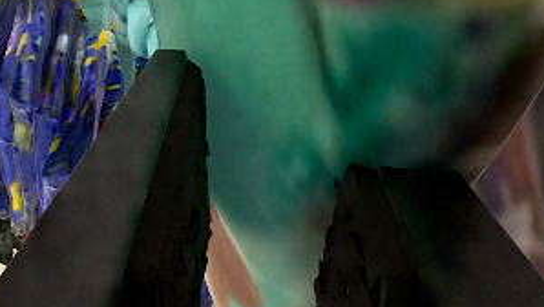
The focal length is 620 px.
What depth does the camera see the spot at pixel (x=62, y=123) at (inches)?

20

Guess how far the spot at pixel (x=221, y=121) is from the lens. (Unit: inches)

3

Assess if the spot at pixel (x=501, y=4) is at a larger distance from the camera than the spot at pixel (x=236, y=116). Reply YES or NO.

NO

hey which is further back, the spot at pixel (x=79, y=95) or the spot at pixel (x=214, y=156)

spot at pixel (x=79, y=95)

Judge whether the spot at pixel (x=238, y=95) lies more than 1.8 inches away from the camera. Reply YES or NO.

YES

